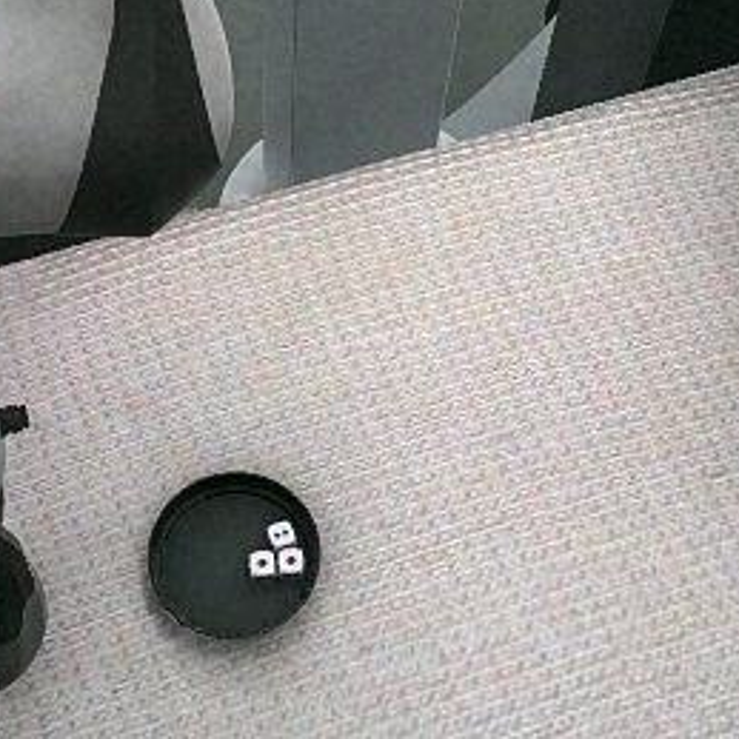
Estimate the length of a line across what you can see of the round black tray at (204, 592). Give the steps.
True size ≈ 8.5 cm
Edge pixels: (235, 470), (235, 644)
Size in the image = 644 - 470 = 174 px
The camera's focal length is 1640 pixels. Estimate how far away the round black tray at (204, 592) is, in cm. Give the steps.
Distance = focal length × true size / size in the image = 1640 × 8.5 / 174 = 80.1 cm
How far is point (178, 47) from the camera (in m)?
0.49
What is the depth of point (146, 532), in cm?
79.1
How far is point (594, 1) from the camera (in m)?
1.23
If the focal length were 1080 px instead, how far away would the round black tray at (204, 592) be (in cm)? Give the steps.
Distance = focal length × true size / size in the image = 1080 × 8.5 / 174 = 52.8 cm
